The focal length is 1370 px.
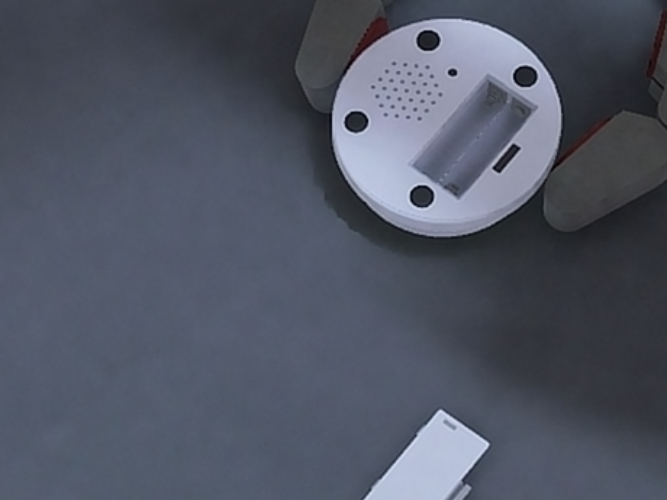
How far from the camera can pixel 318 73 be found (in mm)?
555

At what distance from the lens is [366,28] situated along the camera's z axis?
21.90 inches

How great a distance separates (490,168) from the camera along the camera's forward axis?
533 mm

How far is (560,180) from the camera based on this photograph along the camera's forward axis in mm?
534

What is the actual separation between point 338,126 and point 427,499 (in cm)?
14.8

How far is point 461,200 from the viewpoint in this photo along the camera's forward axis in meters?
0.529

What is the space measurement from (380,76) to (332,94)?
25 mm

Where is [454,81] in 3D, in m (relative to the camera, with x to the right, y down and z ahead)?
(0.047, -0.066, 0.548)

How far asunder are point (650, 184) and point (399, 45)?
0.112 m

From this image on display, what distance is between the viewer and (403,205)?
52.9 cm

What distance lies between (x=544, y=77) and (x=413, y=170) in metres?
0.064

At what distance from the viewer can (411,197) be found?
52.9 centimetres

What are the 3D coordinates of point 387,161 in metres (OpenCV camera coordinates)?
(0.021, -0.034, 0.536)

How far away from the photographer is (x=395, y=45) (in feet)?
1.820
